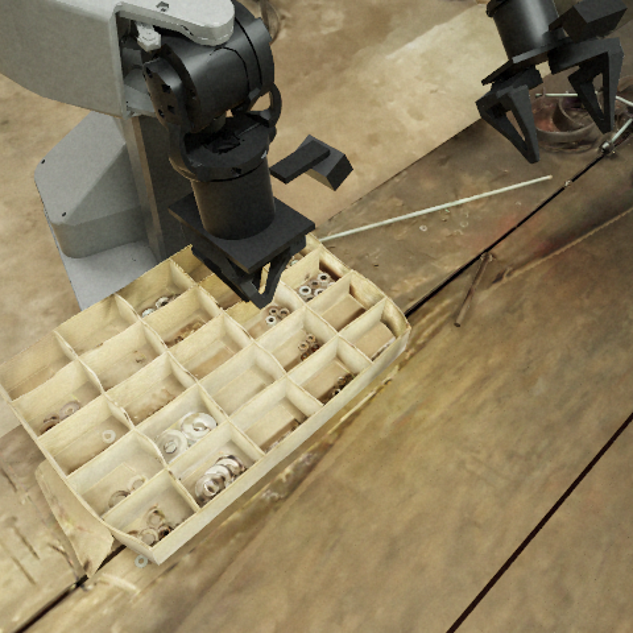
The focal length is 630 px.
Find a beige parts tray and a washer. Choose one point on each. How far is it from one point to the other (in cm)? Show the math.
Beige parts tray: pixel (91, 365), depth ≈ 56.8 cm
Washer: pixel (191, 421), depth ≈ 55.3 cm
Offset in the image plane ≈ 10.4 cm
Depth offset = 56.8 - 55.3 = 1.5 cm
Total distance = √(offset in the image plane² + depth offset²) = √(10.4² + 1.5²) = 10.5 cm
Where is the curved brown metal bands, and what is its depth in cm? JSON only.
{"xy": [575, 132], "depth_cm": 75.9}
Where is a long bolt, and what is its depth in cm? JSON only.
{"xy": [484, 257], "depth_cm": 67.7}
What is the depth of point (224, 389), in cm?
57.8
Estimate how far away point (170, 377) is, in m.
0.58
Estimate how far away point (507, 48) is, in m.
0.65
